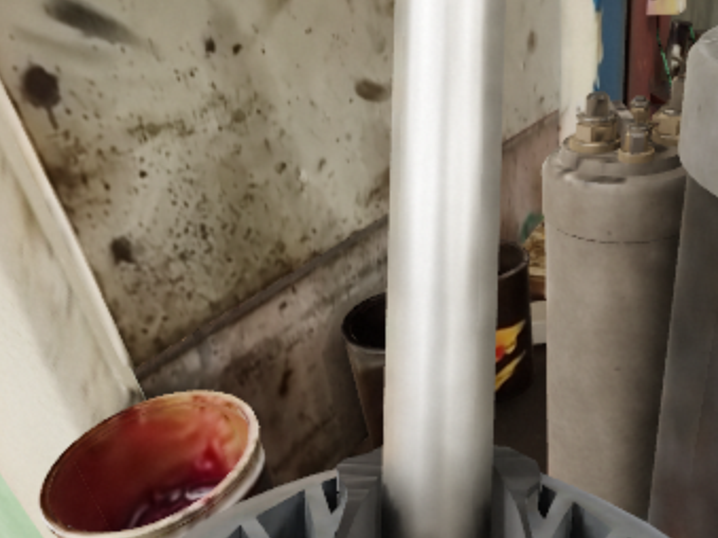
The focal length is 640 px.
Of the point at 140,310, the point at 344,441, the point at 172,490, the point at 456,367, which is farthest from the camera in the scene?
the point at 344,441

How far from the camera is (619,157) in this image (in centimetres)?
19.5

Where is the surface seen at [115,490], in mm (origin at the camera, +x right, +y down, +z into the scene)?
(-142, 133, 398)

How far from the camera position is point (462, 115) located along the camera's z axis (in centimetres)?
9.1

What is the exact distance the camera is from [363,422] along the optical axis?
0.614m

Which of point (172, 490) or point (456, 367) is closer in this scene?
point (456, 367)

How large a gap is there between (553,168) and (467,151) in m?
0.132

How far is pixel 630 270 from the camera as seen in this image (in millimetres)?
202

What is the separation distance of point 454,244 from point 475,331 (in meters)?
0.013

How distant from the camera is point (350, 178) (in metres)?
0.529

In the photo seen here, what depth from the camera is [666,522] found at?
0.649 feet

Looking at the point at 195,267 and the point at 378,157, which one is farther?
the point at 378,157

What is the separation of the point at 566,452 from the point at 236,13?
330 mm

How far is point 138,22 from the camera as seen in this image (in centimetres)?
37.7

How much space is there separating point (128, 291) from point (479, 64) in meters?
0.334

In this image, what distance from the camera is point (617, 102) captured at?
0.723 ft

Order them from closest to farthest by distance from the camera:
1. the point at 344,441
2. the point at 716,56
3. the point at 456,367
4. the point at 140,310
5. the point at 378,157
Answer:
the point at 456,367 → the point at 716,56 → the point at 140,310 → the point at 378,157 → the point at 344,441

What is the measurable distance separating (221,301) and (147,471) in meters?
0.115

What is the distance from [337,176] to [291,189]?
0.052 metres

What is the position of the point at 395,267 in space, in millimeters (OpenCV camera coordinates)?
(6, 0, 95)

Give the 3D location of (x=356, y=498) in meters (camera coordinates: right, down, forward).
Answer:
(0.000, 0.032, 0.086)

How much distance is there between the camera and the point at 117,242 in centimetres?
38.1

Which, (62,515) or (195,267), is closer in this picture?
(62,515)
